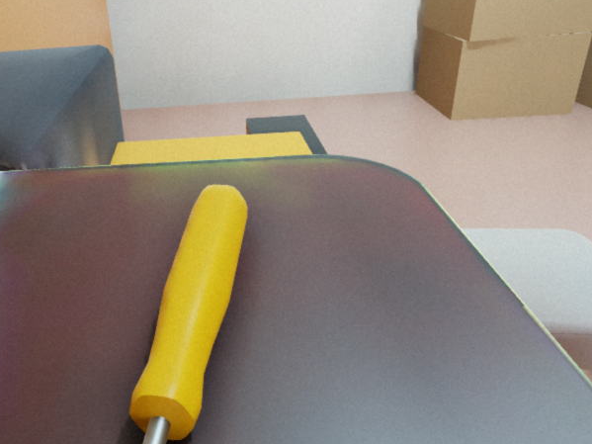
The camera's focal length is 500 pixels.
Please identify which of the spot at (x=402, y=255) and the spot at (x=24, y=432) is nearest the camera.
The spot at (x=24, y=432).
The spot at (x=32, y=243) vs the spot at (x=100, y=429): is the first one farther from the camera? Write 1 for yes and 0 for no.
1
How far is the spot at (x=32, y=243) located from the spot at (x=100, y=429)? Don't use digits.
Sixty-nine millimetres.
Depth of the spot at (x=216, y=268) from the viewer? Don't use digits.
One hundred ten millimetres.
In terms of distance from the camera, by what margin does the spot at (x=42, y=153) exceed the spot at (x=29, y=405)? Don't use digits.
Three hundred forty-seven millimetres.
